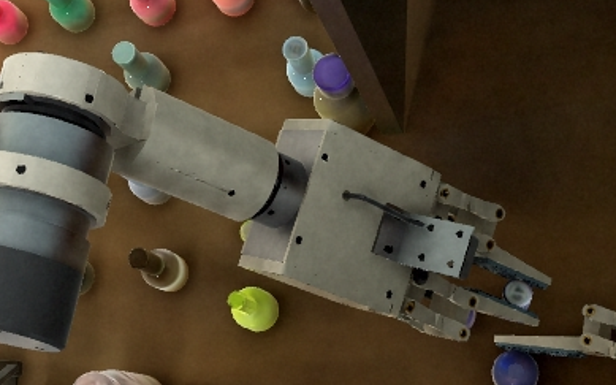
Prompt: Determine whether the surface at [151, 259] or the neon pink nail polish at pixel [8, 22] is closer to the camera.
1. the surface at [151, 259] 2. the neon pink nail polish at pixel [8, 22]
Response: 1. the surface at [151, 259]

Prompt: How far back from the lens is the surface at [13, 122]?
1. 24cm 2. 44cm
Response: 2. 44cm

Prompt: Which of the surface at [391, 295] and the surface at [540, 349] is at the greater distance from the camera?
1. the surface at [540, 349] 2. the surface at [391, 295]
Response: 1. the surface at [540, 349]

